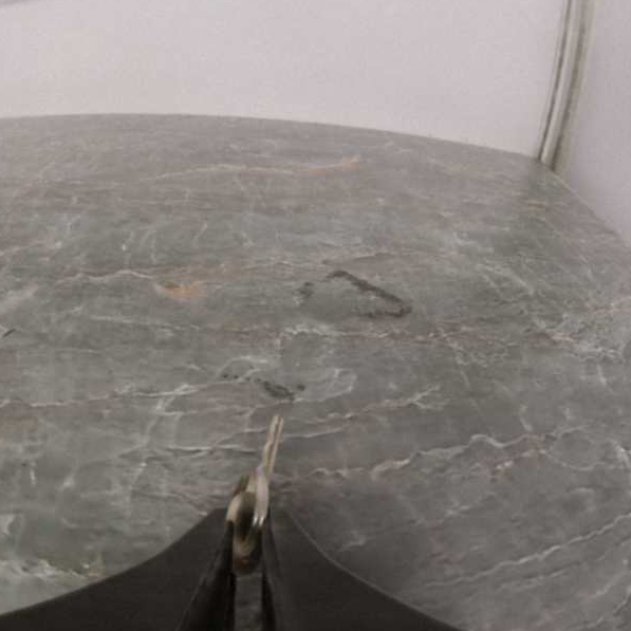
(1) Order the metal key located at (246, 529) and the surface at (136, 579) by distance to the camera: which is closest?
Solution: the surface at (136, 579)
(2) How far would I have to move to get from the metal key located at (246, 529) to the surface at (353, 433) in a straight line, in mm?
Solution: roughly 60 mm
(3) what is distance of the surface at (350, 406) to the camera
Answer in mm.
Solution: roughly 135 mm
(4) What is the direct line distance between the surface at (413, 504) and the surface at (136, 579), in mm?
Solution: roughly 91 mm
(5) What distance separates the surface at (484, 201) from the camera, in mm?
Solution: roughly 286 mm
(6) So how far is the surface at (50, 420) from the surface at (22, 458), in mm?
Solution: roughly 17 mm
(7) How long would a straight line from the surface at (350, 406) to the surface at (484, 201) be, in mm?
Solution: roughly 221 mm
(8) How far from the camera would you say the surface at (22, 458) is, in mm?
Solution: roughly 98 mm
